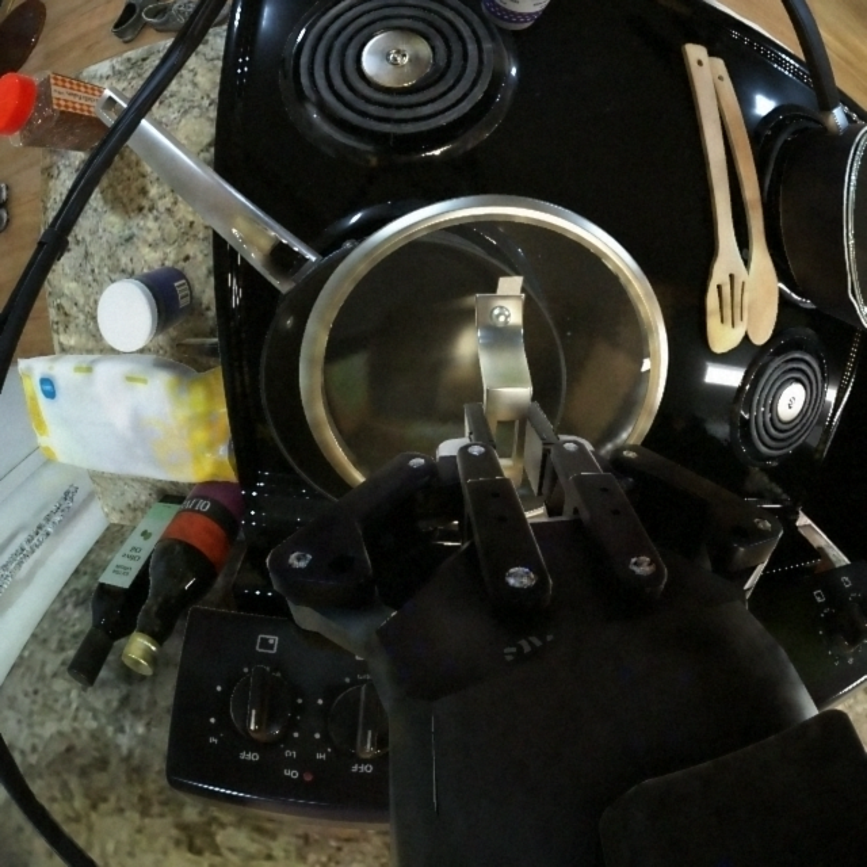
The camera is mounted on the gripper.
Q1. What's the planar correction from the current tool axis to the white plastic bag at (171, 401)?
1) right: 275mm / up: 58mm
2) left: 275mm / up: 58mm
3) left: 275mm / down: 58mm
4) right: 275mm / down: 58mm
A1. 3

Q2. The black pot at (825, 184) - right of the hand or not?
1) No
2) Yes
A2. 2

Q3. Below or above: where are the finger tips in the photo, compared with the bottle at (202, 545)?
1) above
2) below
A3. 1

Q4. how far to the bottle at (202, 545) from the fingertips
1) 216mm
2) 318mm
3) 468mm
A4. 2

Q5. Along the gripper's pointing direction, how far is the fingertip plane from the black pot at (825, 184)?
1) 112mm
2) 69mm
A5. 1

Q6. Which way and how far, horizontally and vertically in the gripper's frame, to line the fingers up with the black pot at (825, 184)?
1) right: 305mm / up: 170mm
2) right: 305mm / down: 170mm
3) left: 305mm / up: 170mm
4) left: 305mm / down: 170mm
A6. 1

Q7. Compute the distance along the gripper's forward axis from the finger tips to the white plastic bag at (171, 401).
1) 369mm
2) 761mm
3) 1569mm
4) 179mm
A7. 4

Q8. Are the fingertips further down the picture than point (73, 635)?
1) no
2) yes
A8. 1

